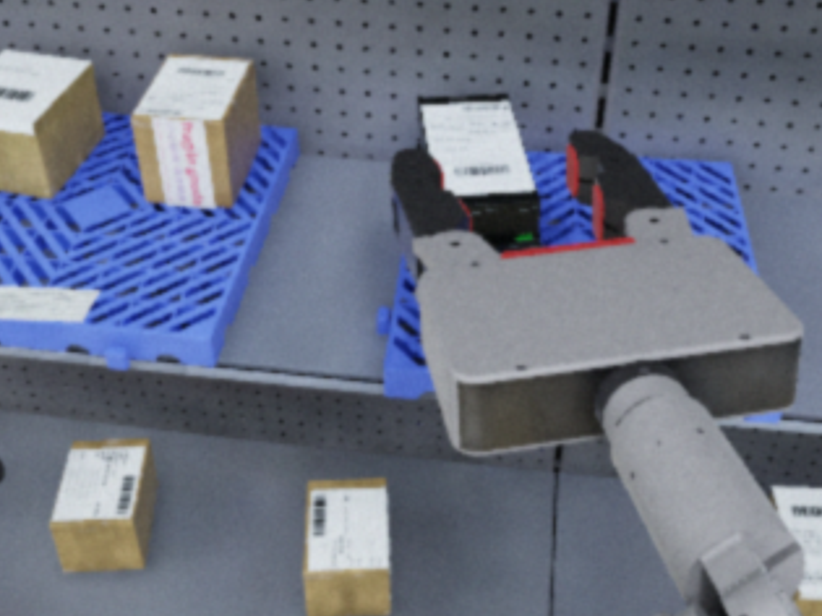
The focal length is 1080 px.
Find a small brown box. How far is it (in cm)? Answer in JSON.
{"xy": [45, 126], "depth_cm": 94.1}
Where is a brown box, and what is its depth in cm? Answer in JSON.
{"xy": [356, 575], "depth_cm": 112.7}
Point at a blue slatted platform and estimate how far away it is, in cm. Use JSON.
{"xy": [37, 314], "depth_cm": 84.7}
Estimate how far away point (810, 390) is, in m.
0.84
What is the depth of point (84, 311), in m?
0.85
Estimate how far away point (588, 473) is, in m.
1.34
